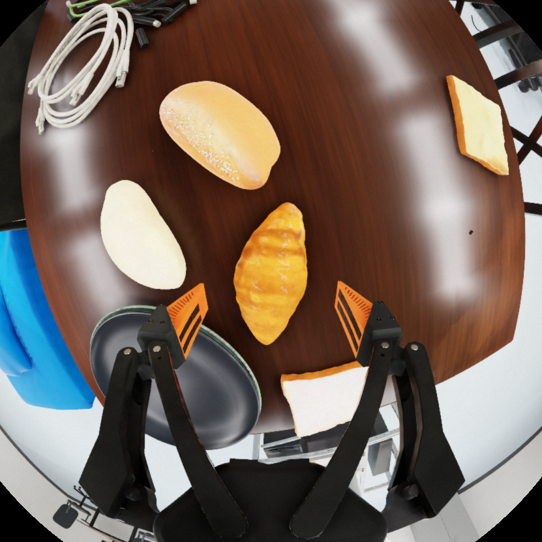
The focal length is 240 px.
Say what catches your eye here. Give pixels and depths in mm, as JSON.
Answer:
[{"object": "orange bread roll", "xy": [223, 114], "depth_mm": 152}, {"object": "orange croissant", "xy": [282, 273], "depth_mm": 201}, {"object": "yellow bread slice", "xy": [471, 115], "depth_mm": 182}, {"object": "pale bun", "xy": [132, 212], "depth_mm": 186}, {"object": "coiled white cable", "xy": [123, 67], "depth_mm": 175}, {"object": "dining chair", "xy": [530, 207], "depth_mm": 320}]

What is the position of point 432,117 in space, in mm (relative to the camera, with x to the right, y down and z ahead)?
(198, -185, 201)

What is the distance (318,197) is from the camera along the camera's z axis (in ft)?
0.758

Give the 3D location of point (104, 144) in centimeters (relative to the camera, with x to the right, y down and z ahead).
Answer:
(-20.5, -15.4, 21.3)

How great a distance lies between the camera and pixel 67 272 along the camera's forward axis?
0.836ft

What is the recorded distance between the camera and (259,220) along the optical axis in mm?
238

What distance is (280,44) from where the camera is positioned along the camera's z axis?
18.4 cm

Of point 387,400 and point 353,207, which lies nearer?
point 353,207

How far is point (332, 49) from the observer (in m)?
0.184

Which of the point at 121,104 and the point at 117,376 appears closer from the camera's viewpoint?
the point at 117,376

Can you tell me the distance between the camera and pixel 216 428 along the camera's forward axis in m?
0.295

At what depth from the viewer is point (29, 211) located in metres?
0.231

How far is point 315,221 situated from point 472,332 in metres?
0.312

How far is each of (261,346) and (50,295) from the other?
34.6 cm

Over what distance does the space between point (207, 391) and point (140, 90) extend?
38.8cm

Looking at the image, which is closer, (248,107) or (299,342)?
(248,107)

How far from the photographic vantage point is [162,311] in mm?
151

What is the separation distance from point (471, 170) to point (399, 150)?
122 millimetres
